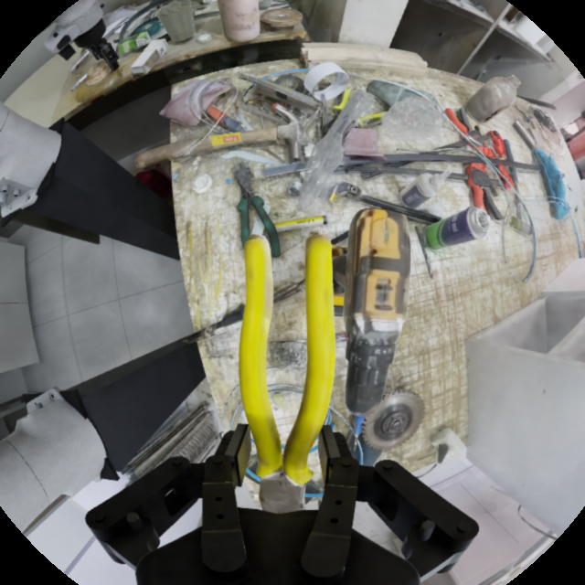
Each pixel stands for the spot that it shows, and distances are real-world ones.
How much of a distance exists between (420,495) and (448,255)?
1.527 feet

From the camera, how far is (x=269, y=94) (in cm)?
40.6

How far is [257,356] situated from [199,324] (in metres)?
0.311

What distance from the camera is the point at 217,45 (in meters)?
0.330

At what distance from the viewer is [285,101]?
0.408 m

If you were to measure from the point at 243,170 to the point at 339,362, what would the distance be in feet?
1.220

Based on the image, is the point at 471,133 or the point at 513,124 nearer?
the point at 471,133

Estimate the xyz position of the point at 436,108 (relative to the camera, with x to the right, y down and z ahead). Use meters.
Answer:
(0.315, -0.403, 0.376)

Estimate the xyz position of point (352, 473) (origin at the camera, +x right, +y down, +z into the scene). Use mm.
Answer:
(26, 78, 85)

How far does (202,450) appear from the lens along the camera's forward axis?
99.4 cm

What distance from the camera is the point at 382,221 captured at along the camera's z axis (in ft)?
0.678

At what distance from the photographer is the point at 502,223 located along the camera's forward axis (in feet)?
1.409

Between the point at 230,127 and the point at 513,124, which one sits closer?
the point at 230,127

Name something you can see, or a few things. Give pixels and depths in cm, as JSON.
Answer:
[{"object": "yellow handled pliers", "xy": [290, 493], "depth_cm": 11.9}, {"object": "long grey bar", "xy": [428, 158], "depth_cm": 39.5}, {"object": "dusty bottle", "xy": [494, 96], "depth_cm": 32.0}, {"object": "blue cloth", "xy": [548, 183], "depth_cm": 40.9}, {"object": "cordless drill", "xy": [378, 303], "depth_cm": 20.1}]

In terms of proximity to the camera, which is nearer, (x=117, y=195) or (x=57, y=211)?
(x=57, y=211)

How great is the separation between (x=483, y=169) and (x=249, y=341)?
618 millimetres

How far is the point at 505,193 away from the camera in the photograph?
0.416m

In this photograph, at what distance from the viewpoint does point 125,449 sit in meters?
0.309
